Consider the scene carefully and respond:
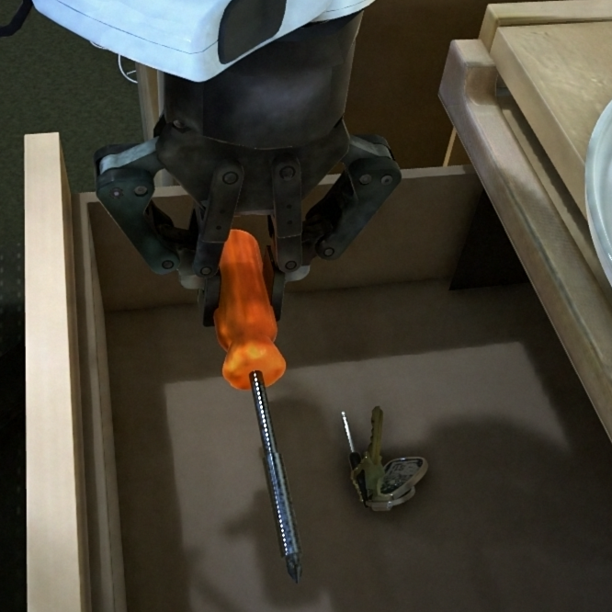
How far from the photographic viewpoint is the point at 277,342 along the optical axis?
50.8 centimetres

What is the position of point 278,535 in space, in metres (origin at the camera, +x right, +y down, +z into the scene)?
(-0.011, 0.094, 0.333)

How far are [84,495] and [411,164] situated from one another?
0.388 meters

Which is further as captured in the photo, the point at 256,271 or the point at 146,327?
the point at 146,327

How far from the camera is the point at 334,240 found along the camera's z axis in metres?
0.386

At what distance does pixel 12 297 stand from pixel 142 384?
31.50 inches

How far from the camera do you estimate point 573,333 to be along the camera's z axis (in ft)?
1.164

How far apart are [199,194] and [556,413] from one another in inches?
10.50

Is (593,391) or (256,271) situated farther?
(256,271)

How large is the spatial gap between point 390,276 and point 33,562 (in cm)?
31.6

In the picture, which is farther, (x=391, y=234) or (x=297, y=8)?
(x=391, y=234)

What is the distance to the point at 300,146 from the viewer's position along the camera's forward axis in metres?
0.344

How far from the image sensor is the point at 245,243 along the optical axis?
1.396 feet

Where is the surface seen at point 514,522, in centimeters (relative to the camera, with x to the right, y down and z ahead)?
(11.3, 11.8, 44.2)

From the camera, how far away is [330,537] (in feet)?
1.400

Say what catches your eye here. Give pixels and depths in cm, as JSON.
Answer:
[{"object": "orange screwdriver", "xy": [249, 364], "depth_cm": 38.1}, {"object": "keys", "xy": [414, 469], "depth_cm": 44.0}]

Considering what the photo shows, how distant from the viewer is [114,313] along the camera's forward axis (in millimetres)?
510

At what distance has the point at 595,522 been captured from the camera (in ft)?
1.466
